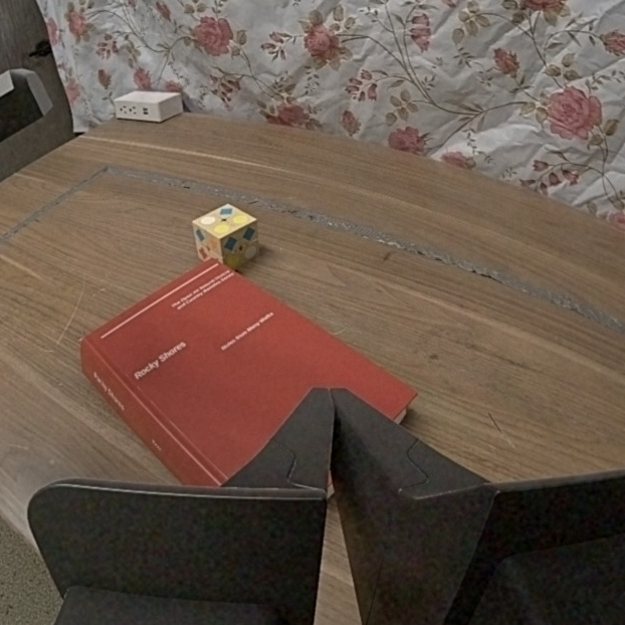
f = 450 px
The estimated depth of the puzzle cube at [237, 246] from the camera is 46 cm.
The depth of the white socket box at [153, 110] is 81 cm.
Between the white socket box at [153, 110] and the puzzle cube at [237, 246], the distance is 54 cm.
